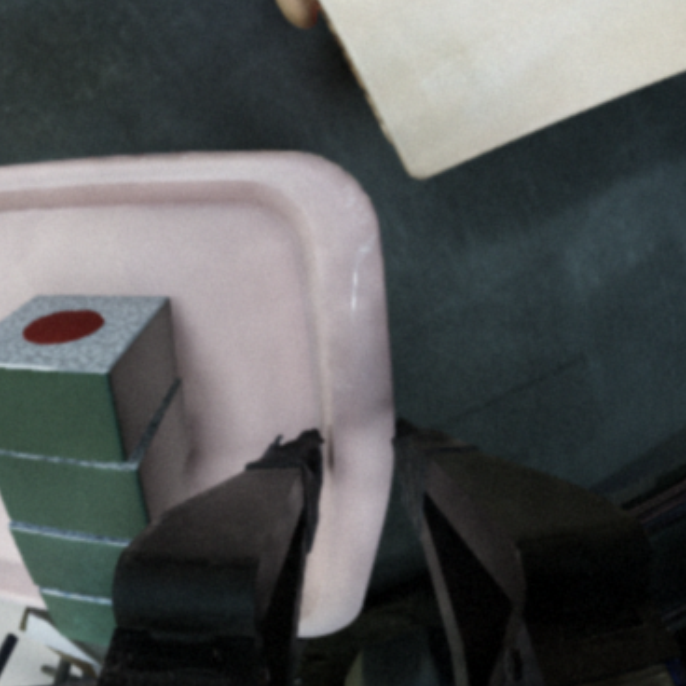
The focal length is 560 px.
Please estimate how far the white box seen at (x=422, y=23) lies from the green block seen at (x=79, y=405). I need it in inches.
About 5.2 inches.

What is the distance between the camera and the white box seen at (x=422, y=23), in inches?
About 5.6 inches from the camera.

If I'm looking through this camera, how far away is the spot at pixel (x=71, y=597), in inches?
Approximately 4.8 inches.

